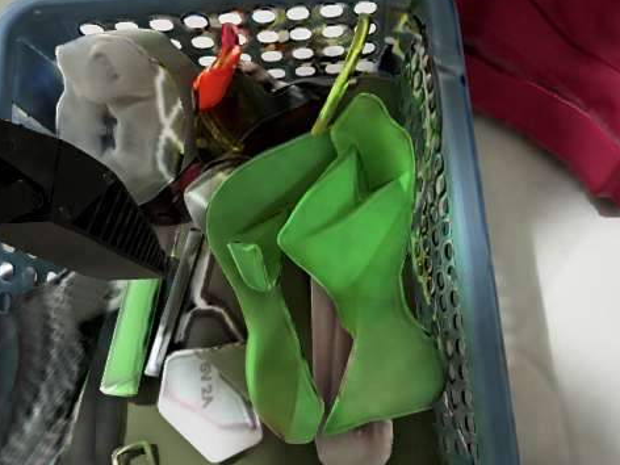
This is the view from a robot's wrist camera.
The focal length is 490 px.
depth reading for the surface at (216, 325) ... 10.0 in
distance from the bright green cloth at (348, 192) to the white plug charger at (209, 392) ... 4.5 in
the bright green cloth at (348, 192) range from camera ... 8.1 in
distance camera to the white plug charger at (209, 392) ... 9.2 in
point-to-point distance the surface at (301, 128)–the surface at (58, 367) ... 6.3 in
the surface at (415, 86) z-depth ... 9.9 in
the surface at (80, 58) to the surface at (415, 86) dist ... 6.1 in
